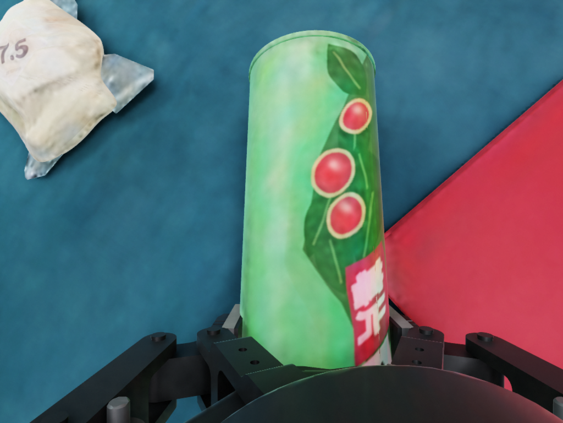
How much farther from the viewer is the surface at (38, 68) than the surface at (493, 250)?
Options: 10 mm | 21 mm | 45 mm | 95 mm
45 mm
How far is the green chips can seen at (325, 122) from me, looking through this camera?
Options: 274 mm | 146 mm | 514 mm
146 mm
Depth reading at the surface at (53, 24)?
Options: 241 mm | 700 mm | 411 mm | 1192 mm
241 mm
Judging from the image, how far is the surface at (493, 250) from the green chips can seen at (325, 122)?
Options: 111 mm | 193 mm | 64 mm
111 mm
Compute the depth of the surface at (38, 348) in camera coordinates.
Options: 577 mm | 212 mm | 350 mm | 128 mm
212 mm
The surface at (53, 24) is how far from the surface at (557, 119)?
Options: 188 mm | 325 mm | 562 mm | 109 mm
325 mm
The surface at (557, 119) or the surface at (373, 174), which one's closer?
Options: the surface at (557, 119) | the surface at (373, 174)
the surface at (373, 174)
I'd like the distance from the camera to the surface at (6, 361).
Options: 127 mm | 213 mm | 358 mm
213 mm
